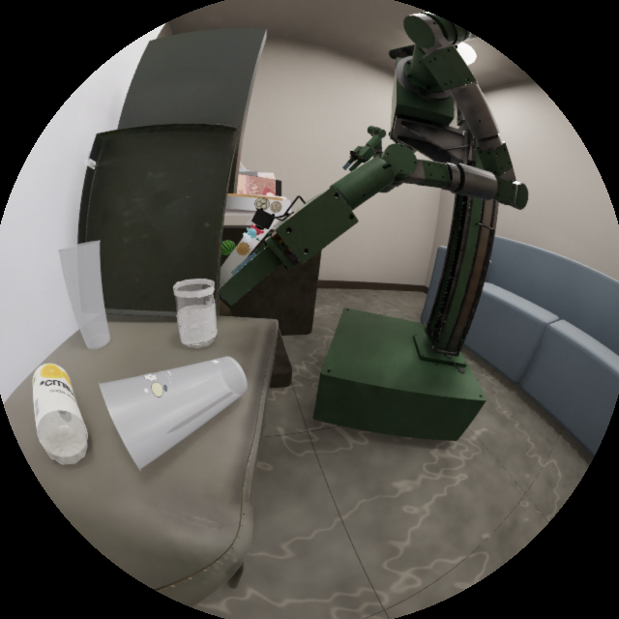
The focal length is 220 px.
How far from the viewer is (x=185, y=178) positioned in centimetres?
34.1

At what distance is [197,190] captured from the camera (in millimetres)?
358

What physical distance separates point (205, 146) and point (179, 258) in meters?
0.246

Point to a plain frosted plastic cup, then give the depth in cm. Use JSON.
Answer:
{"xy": [80, 258], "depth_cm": 19.1}

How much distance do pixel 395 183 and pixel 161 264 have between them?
1.461 feet

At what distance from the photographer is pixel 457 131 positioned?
38.0cm

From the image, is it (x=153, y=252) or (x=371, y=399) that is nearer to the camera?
(x=153, y=252)

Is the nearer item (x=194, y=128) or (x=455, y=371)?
(x=194, y=128)

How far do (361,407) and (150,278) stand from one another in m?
0.610

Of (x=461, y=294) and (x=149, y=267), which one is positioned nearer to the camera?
(x=149, y=267)

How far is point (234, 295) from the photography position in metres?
0.238

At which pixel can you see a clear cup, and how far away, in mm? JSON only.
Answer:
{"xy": [198, 311], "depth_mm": 287}

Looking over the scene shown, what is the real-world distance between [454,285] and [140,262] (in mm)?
800

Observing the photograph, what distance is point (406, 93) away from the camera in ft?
1.122

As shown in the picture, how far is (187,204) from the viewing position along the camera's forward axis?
14.06 inches

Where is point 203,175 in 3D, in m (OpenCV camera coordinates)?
(-0.214, -0.271, 0.355)

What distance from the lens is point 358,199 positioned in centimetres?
24.5

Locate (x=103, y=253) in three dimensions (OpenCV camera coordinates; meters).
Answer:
(-0.432, -0.117, 0.312)

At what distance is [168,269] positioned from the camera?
37.4cm
